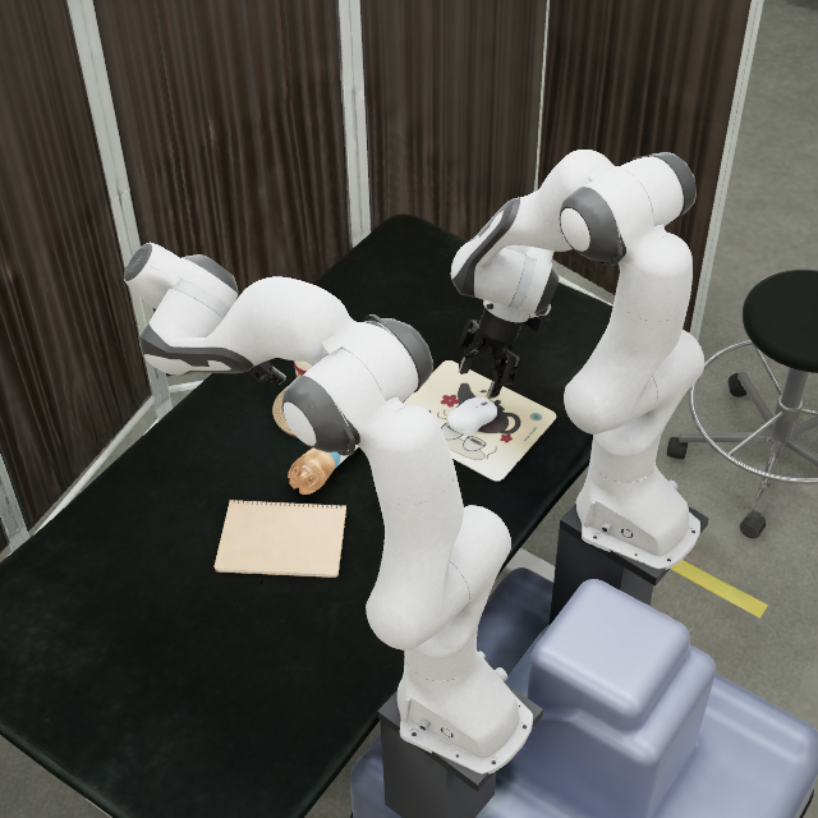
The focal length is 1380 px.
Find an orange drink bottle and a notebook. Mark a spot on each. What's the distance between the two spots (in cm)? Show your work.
Orange drink bottle: at (317, 473), depth ≈ 250.3 cm
Notebook: at (254, 551), depth ≈ 244.4 cm
Difference in the image plane ≈ 17.2 cm
Depth difference = 250.3 − 244.4 = 5.9 cm
Distance = √(difference in the image plane² + depth difference²) = √(17.2² + 5.9²) = 18.2 cm
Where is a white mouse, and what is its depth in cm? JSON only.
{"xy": [473, 416], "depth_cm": 262.4}
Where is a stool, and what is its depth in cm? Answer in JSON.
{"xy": [782, 313], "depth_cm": 315.2}
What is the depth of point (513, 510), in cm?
250.9
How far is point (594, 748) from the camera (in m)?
2.289
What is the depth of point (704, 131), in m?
3.194
